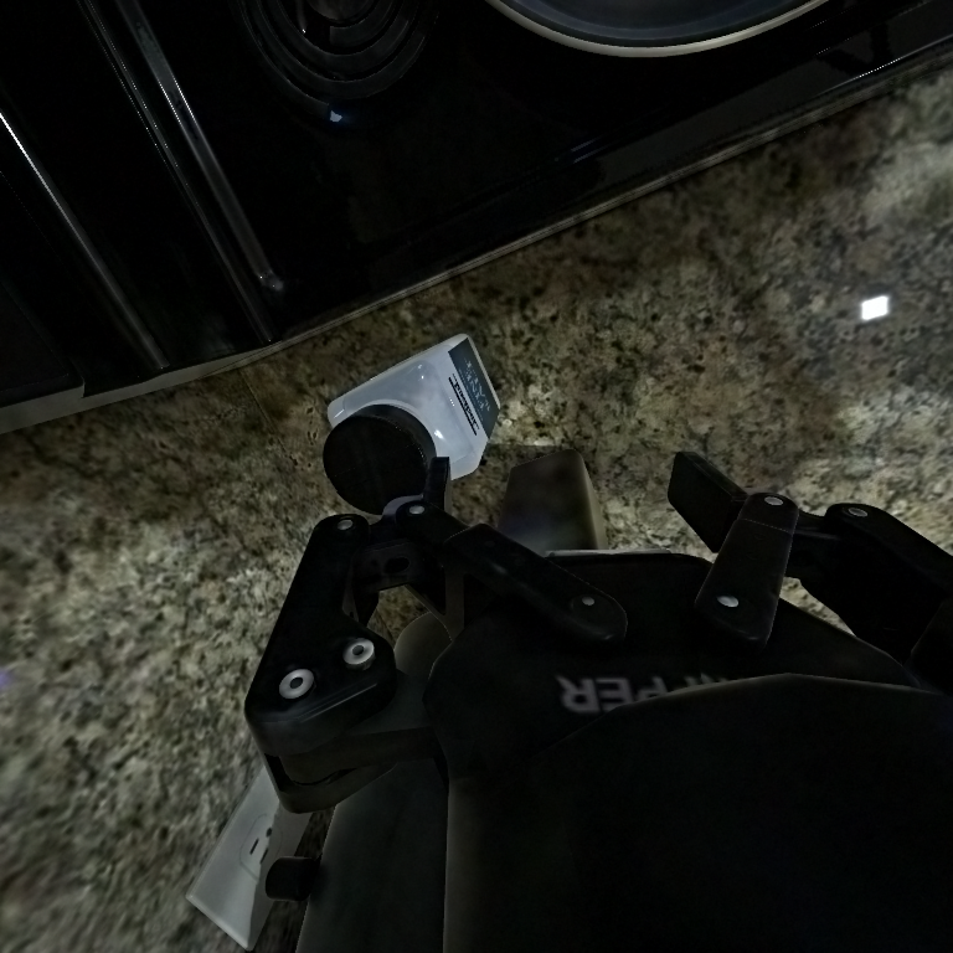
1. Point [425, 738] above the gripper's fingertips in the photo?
No.
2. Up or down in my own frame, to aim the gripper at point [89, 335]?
Up.
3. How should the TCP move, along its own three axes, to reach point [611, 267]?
Right by 6.6 cm / up by 7.4 cm / forward by 17.7 cm.
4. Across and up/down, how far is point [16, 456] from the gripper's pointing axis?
Left by 28.2 cm / down by 1.8 cm.
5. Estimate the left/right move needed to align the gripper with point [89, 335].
Left by 23.0 cm.
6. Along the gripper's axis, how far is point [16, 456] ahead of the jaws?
About 5.0 cm.
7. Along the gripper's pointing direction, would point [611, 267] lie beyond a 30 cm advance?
No.
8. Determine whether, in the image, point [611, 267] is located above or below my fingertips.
Above.
